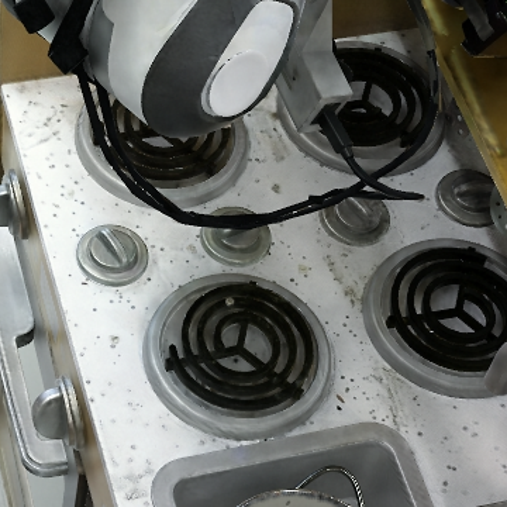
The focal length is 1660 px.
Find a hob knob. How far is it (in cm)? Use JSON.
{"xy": [120, 257], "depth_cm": 120.6}
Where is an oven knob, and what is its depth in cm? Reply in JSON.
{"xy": [47, 404], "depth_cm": 119.5}
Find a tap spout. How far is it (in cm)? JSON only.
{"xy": [497, 372], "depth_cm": 102.4}
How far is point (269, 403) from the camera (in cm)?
114.3
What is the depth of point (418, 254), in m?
1.238
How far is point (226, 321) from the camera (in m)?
1.179
